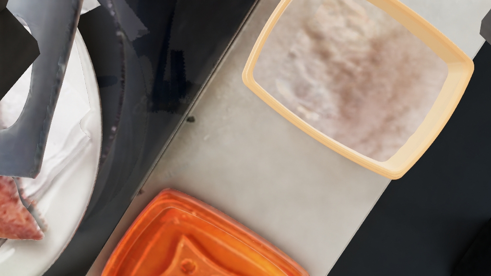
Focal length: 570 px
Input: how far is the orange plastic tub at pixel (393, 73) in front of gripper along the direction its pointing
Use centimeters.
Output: The orange plastic tub at pixel (393, 73): 16.3cm.
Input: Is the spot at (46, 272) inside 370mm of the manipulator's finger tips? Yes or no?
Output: yes
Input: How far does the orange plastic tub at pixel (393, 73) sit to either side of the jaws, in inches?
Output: Roughly 3.1in right for the orange plastic tub at pixel (393, 73).
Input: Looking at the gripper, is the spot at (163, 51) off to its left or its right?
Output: Left for the spot at (163, 51).
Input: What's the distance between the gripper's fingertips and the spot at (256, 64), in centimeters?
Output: approx 18.6cm
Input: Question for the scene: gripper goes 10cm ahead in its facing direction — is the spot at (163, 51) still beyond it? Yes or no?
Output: yes
